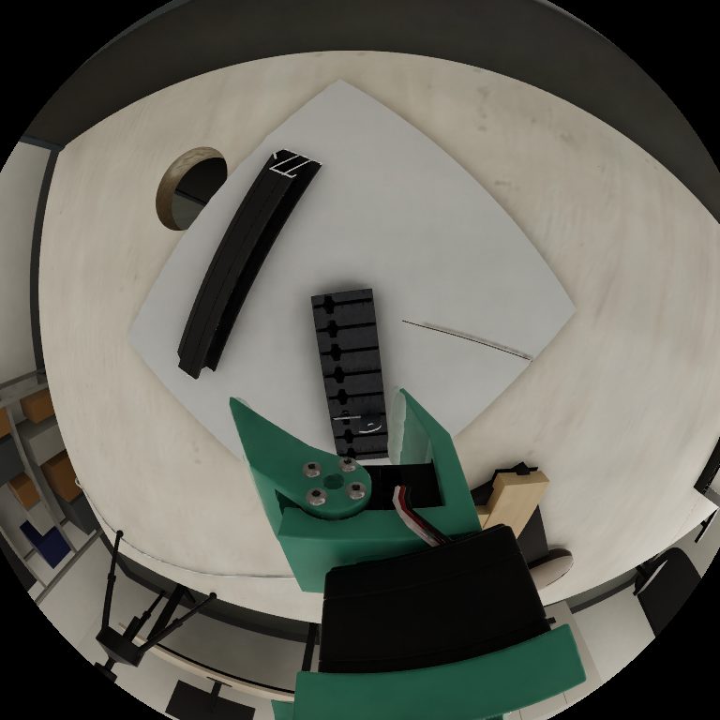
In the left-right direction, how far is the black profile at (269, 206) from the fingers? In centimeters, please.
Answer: 5.2 centimeters to the left.
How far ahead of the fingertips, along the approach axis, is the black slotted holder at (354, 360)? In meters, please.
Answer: 0.045 meters.
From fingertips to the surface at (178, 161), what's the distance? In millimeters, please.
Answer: 272 millimeters.
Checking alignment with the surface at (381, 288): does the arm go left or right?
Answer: Right.
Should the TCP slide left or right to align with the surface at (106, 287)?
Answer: Left.
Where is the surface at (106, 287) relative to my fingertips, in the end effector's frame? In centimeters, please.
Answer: 26.4 centimeters to the left, 7.0 centimeters up, 10.0 centimeters forward.
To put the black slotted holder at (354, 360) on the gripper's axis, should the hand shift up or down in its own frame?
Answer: Up.
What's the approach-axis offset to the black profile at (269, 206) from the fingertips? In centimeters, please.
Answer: 5.3 centimeters.
